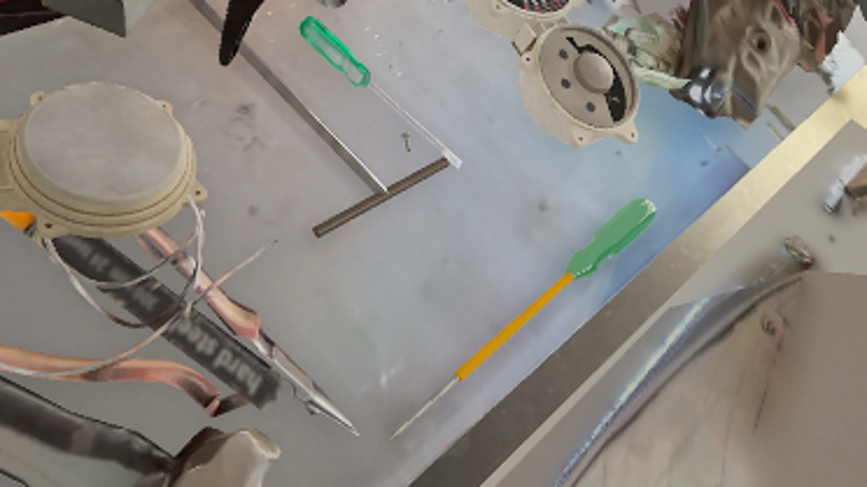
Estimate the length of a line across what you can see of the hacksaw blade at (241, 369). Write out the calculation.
Actual size ≈ 6.7 cm
Opposite edges: (177, 321), (277, 396)
Apparent size = √((277 - 177)² + (396 - 321)²) = 125 px
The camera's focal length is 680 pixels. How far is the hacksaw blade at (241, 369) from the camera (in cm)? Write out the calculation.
Depth = focal length · actual size / apparent size = 680 · 6.7 / 125 = 36.4 cm
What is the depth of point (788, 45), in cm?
57.4
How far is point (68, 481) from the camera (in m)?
0.294
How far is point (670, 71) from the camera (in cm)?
61.2
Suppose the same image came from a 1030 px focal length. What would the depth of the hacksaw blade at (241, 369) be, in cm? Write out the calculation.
Depth = focal length · actual size / apparent size = 1030 · 6.7 / 125 = 55.2 cm
